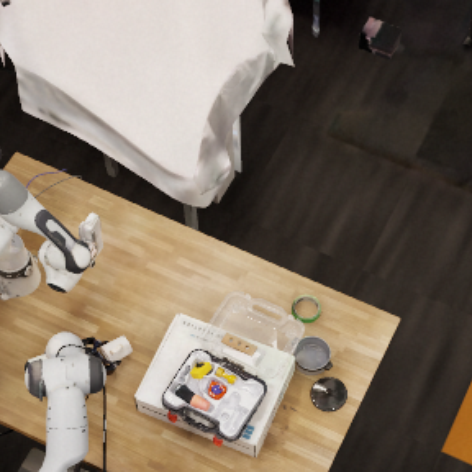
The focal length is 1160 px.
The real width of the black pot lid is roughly twelve centimetres.
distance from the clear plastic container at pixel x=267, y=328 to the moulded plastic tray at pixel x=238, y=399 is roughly twenty-eight centimetres
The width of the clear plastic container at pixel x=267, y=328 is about twenty-five centimetres.
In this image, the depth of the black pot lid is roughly three hundred eighty-two centimetres.
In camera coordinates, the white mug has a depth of three hundred eighty-one centimetres.
